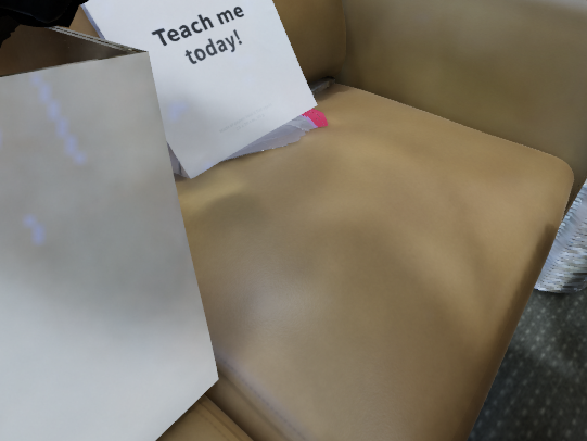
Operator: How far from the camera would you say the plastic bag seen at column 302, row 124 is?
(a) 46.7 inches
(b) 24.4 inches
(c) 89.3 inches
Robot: b
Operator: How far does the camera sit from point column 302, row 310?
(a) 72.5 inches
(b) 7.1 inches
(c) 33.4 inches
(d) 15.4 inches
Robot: d
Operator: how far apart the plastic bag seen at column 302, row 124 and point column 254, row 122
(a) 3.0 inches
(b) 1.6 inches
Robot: a
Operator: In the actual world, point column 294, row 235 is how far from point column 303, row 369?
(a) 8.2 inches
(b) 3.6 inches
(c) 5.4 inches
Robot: c
